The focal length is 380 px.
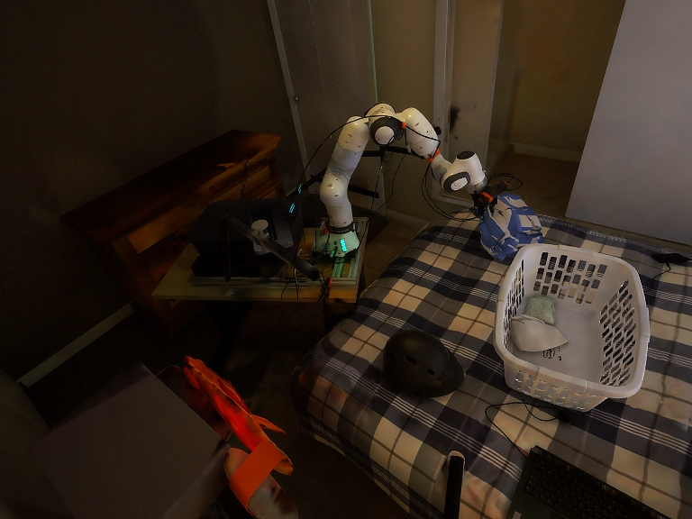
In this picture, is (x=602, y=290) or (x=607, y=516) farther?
(x=602, y=290)

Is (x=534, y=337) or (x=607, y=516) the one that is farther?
(x=534, y=337)

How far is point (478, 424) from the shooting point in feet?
4.031

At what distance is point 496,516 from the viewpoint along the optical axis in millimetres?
1063

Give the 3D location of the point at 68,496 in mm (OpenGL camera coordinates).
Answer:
(-659, -561, -905)

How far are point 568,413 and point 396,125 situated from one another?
1.130m

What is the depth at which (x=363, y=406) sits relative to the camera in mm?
1344

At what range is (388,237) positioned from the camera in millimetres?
3125

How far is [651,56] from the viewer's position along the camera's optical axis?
69.06 inches

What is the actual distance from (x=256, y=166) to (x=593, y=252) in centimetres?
212.6

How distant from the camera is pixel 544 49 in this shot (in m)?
2.670

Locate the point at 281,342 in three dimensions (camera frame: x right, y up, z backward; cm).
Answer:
(-41.2, -53.3, -243.8)

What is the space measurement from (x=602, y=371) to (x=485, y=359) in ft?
1.247

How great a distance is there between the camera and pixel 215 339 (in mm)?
2534

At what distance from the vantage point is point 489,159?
10.364ft

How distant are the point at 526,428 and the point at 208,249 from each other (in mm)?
1496

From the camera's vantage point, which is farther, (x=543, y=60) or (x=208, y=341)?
(x=543, y=60)

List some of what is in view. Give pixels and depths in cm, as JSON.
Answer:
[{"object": "white laundry basket", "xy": [565, 364], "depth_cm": 138.1}, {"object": "small off-white towel", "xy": [541, 336], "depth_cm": 142.2}, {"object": "brown wooden furniture", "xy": [167, 225], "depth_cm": 232.2}, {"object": "black helmet", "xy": [416, 353], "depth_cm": 129.4}, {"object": "orange jacket", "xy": [220, 394], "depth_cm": 115.9}]
